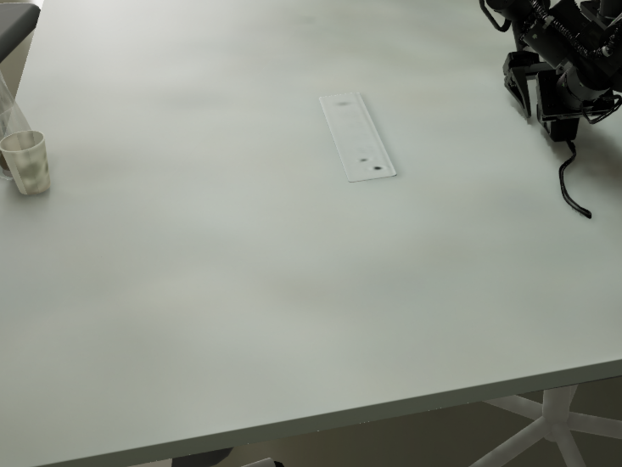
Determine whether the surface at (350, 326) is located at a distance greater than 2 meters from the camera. No.
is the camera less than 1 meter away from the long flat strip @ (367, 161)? No.
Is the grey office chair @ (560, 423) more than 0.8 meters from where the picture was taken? Yes.
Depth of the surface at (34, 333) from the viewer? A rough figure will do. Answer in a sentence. The distance from the camera to the surface at (34, 333) is 1.12 meters.
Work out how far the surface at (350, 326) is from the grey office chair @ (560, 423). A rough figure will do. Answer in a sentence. Measured in 3D, the distance from the surface at (350, 326) to the grey office chair @ (560, 423) is 0.83 meters.
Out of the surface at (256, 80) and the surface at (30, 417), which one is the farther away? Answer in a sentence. Of the surface at (256, 80) and the surface at (30, 417), the one farther from the camera is the surface at (256, 80).
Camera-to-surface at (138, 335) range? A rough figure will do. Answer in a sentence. The surface at (138, 335) appears at a camera distance of 1.09 meters.
